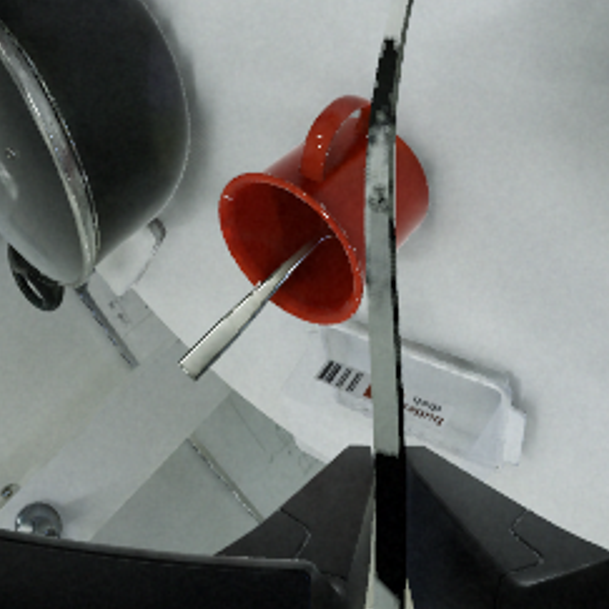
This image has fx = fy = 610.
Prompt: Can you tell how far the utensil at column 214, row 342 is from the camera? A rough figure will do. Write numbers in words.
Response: thirty-four centimetres

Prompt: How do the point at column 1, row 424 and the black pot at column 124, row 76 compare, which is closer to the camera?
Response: the black pot at column 124, row 76

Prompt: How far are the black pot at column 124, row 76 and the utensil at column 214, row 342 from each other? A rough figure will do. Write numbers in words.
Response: seventeen centimetres

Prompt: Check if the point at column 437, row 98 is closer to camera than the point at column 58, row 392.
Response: yes

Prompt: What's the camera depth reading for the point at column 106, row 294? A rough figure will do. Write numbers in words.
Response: one hundred twenty-nine centimetres

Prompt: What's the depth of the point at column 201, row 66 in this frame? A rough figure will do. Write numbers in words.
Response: thirty-eight centimetres

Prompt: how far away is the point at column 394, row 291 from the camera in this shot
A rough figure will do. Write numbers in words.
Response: eight centimetres

